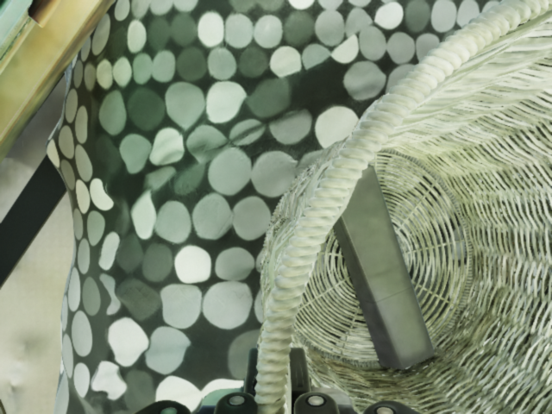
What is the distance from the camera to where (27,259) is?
1.16 meters

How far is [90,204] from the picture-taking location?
1.847 ft

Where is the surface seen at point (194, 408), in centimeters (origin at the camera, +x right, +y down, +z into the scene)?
(-8.7, 21.5, 50.0)

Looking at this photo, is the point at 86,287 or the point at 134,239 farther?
the point at 86,287

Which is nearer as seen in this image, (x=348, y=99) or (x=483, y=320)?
(x=483, y=320)

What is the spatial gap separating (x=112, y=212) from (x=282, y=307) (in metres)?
0.47

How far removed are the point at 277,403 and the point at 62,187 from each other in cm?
105.4

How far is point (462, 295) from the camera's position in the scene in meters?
0.43

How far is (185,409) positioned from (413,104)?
104mm

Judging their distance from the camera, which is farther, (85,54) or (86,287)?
(86,287)

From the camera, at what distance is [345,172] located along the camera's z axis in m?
0.12

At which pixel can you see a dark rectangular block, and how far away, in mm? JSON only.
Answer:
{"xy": [396, 307], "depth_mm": 389}

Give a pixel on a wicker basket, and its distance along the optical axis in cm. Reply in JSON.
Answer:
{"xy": [469, 65], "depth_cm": 16.2}

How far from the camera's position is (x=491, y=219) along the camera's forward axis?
389 millimetres

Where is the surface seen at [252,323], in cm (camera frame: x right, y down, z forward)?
(-2.4, 11.8, 47.4)

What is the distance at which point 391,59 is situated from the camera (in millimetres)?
449

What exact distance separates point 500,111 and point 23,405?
133.0cm

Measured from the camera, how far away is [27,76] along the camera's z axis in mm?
436

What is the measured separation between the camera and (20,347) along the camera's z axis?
1.18 meters
